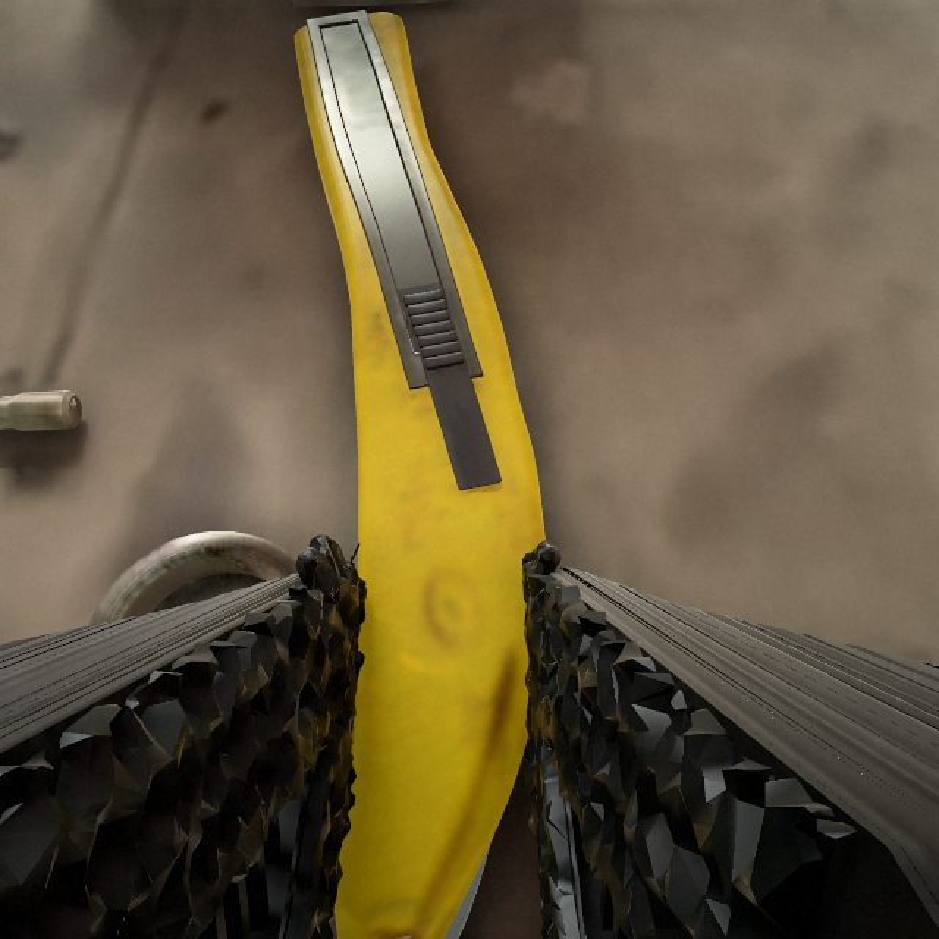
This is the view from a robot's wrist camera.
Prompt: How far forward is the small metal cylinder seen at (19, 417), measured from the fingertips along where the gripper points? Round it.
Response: 3 centimeters

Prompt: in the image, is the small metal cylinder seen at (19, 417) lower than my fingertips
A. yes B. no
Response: B

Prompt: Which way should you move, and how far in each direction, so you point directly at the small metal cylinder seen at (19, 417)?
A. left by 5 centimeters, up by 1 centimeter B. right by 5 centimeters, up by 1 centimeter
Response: A

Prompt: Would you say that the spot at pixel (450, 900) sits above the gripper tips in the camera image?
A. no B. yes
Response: A

